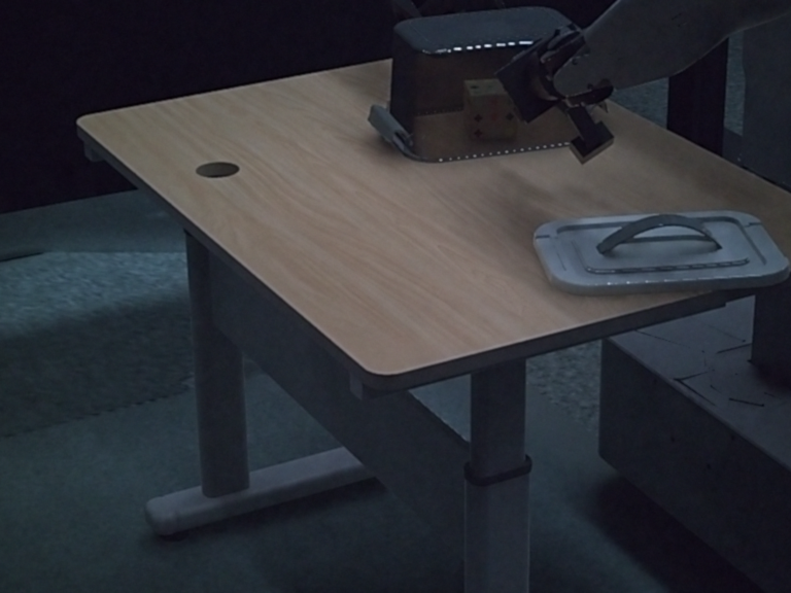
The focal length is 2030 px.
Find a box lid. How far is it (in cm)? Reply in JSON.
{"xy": [640, 249], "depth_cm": 207.1}
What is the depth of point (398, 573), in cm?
263.2
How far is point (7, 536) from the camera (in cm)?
273.1
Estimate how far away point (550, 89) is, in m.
2.12
